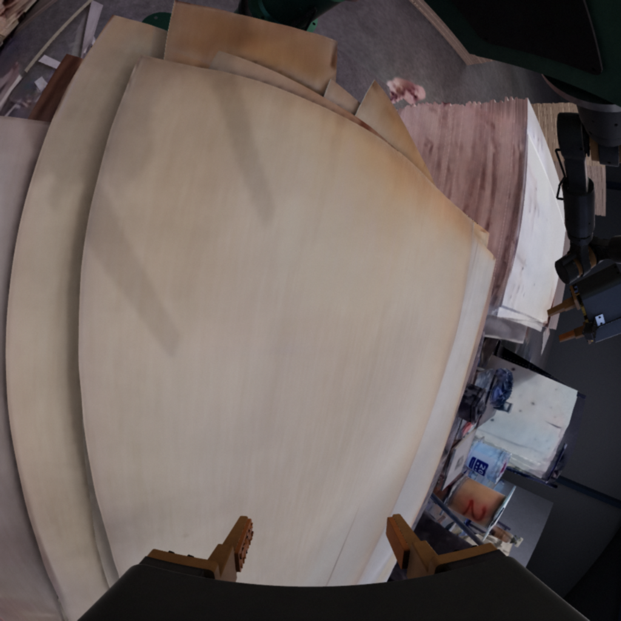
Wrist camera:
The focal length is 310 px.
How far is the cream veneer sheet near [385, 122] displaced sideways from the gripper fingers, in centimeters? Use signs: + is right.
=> +5.9
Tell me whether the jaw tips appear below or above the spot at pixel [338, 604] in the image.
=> above
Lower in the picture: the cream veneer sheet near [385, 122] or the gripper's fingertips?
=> the gripper's fingertips
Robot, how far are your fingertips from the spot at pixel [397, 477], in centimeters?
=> 35.2
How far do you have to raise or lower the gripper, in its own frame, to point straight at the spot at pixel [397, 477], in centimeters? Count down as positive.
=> +10.4
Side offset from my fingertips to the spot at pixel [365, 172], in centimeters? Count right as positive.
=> +3.7
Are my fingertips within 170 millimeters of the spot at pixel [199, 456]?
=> yes
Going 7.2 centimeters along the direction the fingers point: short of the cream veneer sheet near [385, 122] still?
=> no
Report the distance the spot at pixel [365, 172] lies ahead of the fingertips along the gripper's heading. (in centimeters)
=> 5.2
